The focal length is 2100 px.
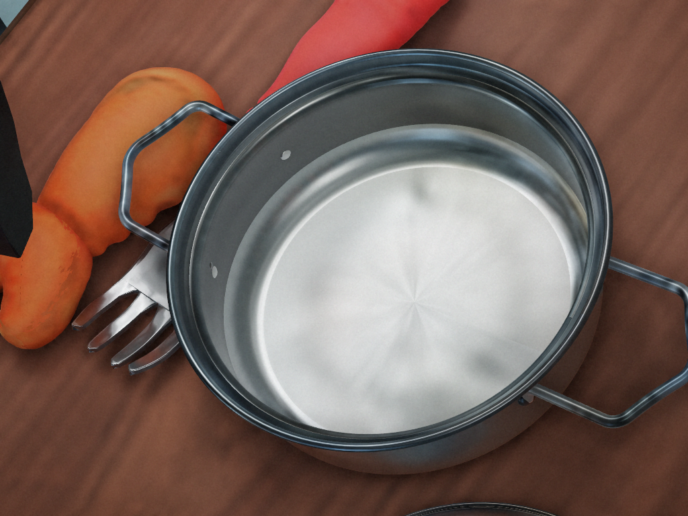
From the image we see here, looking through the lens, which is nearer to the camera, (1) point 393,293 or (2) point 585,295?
(2) point 585,295

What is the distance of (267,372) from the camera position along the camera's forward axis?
0.49 m

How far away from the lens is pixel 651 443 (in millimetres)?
455

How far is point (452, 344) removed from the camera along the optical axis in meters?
0.48

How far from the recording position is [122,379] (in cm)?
49.8

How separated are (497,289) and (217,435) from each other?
0.238 feet

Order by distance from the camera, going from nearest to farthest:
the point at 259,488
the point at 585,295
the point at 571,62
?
the point at 585,295 → the point at 259,488 → the point at 571,62

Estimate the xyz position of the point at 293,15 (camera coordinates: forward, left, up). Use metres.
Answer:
(0.537, 0.013, 0.062)

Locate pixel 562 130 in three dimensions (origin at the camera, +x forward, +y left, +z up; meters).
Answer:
(0.467, -0.048, 0.028)

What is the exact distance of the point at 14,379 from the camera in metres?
0.51

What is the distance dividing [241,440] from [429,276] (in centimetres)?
5.8

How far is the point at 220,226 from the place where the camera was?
486mm

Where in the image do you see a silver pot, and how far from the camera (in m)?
[433,306], 0.484 m

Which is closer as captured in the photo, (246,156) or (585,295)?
(585,295)

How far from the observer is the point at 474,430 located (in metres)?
0.45

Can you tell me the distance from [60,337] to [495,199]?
0.11m

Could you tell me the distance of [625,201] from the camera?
0.49m
